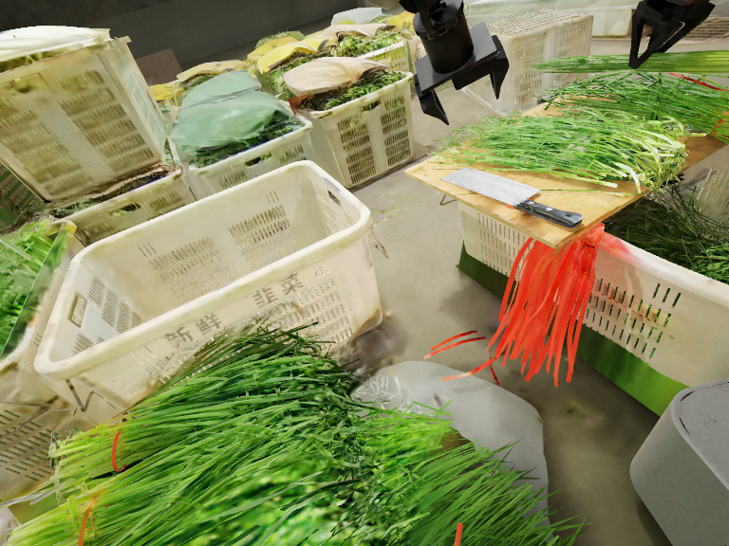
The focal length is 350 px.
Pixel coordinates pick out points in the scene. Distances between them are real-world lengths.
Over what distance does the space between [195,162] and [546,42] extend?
1636 mm

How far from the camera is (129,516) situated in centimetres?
49.3

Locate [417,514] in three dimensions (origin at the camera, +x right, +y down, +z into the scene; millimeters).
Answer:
(82, 378, 545)

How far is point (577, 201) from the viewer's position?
56.6 centimetres

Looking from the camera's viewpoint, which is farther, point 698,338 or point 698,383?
point 698,383

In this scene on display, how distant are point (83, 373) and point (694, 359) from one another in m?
0.998

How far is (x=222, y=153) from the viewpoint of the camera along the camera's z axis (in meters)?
1.232

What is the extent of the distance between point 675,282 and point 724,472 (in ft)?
0.711

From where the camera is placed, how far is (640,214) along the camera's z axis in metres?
0.769

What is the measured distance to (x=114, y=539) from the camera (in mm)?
490

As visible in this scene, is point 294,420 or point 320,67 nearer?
point 294,420

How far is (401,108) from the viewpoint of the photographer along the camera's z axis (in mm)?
1501

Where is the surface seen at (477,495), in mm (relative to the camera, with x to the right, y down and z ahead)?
(182, 357, 558)

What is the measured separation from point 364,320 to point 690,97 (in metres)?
0.831

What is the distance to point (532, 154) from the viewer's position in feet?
2.161

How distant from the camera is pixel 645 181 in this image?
52.2 cm

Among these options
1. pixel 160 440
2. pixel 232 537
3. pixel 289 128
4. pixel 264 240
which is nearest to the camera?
pixel 232 537
